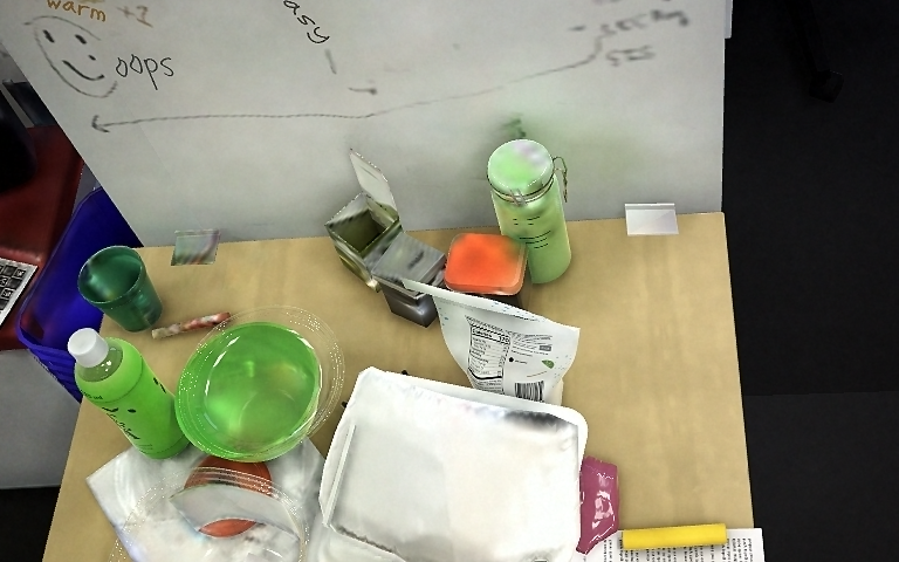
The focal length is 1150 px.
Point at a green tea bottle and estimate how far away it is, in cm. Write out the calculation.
Location: (127, 385)
Edges: (105, 414), (150, 368)
Span in pixels = √((150 − 105)² + (414 − 368)²) = 64 px
Real span ≈ 6.3 cm
Depth = focal length × real span / span in pixels = 1150 × 6.3 / 64 = 113.2 cm
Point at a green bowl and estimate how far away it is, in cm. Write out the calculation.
Location: (265, 357)
Edges: (200, 444), (323, 322)
Span in pixels = √((323 − 200)² + (444 − 322)²) = 173 px
Real span ≈ 17.3 cm
Depth = focal length × real span / span in pixels = 1150 × 17.3 / 173 = 115.0 cm
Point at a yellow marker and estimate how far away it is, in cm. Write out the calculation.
Location: (657, 540)
Edges: (622, 540), (726, 533)
Span in pixels = √((726 − 622)² + (540 − 533)²) = 104 px
Real span ≈ 9.6 cm
Depth = focal length × real span / span in pixels = 1150 × 9.6 / 104 = 106.2 cm
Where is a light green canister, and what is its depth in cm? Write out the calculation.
Location: (535, 217)
Edges: (496, 212), (562, 210)
Span in pixels = √((562 − 496)² + (212 − 210)²) = 66 px
Real span ≈ 7.1 cm
Depth = focal length × real span / span in pixels = 1150 × 7.1 / 66 = 123.7 cm
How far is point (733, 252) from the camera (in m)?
2.122
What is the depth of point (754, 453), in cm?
190.6
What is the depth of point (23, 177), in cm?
175.8
